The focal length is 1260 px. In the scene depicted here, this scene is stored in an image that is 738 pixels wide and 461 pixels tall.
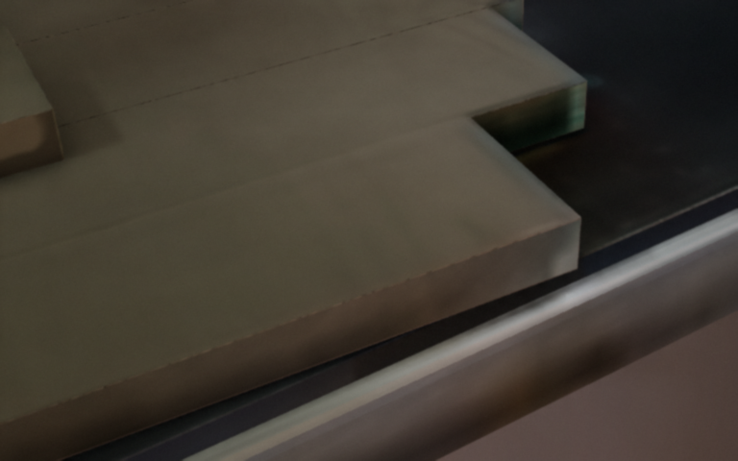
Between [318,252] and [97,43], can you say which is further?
[97,43]

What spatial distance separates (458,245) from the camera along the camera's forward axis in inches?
15.30

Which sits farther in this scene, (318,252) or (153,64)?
(153,64)

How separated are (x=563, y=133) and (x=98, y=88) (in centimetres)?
17.7

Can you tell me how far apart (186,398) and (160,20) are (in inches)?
8.30

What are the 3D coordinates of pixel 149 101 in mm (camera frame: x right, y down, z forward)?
(-82, -48, 467)

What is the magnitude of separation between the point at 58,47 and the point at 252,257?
16.8 cm

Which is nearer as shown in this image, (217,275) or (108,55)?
(217,275)

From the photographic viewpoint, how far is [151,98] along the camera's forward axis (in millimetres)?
469

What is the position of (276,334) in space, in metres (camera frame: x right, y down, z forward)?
(-0.027, 0.030, 0.364)

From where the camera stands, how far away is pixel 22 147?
0.427m

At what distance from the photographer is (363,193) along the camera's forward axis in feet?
1.356

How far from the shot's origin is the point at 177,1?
1.750 ft

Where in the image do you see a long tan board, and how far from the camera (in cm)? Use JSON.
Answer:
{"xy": [392, 84], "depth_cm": 46.9}

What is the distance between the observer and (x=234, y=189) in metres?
0.418

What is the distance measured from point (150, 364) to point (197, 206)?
0.249ft

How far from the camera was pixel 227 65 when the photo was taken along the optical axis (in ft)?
1.595

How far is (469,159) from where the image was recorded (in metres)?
0.426
